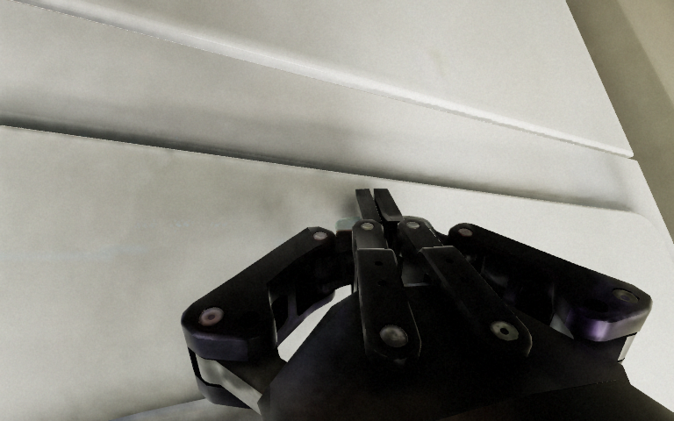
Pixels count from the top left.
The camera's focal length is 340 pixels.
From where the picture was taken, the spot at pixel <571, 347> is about 8 centimetres away.
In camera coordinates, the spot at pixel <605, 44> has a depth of 56 centimetres.
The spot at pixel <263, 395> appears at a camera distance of 7 centimetres.
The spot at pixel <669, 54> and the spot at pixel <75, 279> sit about 80 centimetres from each other.
